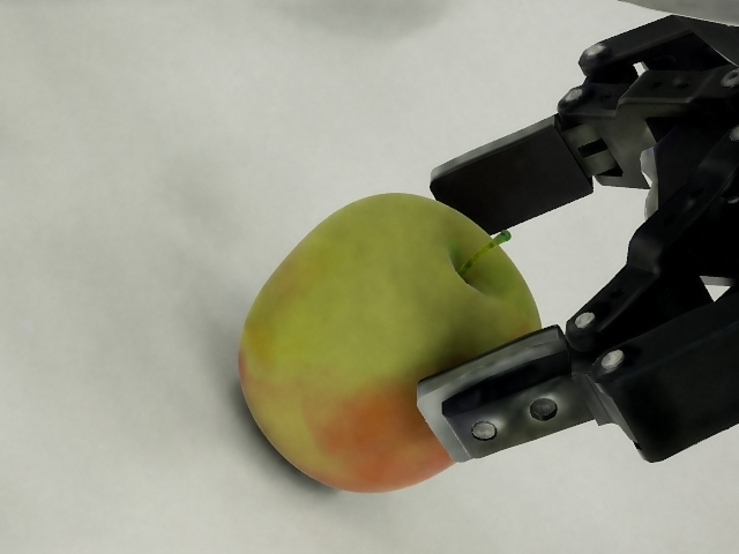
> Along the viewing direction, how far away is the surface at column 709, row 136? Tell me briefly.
614 millimetres.
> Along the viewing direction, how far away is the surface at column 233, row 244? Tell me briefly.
690 millimetres.
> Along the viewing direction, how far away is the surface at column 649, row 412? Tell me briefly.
558 millimetres.
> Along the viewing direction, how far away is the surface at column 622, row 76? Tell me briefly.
665 millimetres.
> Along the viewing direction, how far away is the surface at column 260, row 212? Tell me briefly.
711 millimetres.
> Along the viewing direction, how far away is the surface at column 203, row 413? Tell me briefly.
627 millimetres.
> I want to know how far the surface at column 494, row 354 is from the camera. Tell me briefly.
586 millimetres from the camera.
